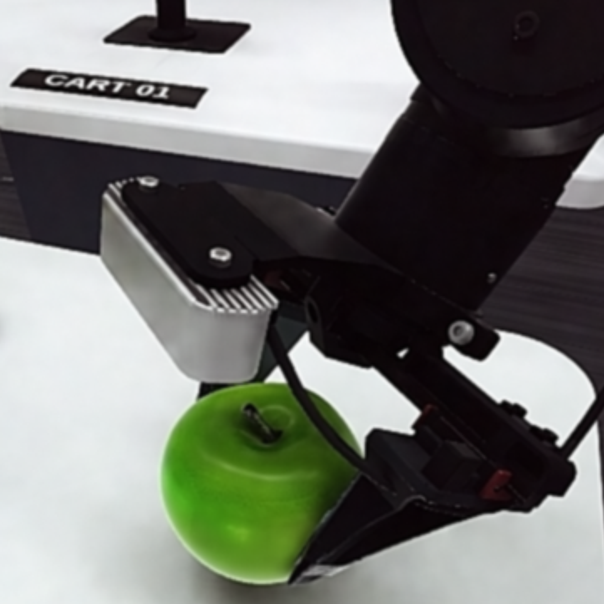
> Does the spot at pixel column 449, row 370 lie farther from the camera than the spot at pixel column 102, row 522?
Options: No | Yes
No
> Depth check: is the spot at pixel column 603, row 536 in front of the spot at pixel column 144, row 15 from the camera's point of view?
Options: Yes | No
Yes
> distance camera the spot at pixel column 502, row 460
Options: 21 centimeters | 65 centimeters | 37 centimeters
21 centimeters
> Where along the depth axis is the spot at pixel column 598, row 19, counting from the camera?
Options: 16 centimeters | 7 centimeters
16 centimeters
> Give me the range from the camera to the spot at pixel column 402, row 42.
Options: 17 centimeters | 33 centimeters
17 centimeters
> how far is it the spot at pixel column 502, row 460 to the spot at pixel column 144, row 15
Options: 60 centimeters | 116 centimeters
60 centimeters
